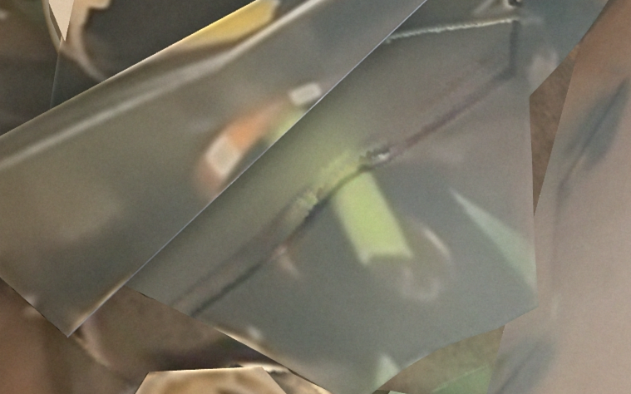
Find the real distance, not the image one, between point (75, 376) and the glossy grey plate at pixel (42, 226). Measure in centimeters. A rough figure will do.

~4 cm.

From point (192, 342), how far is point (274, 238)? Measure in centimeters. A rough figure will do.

~4 cm.

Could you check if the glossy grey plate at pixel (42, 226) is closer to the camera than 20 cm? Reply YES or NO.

YES.

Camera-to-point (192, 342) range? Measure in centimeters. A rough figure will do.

~16 cm.

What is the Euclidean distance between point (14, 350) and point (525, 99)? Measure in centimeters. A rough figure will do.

~17 cm.

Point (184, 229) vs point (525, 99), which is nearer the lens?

Point (184, 229).

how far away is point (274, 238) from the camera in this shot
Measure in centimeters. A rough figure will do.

~15 cm.

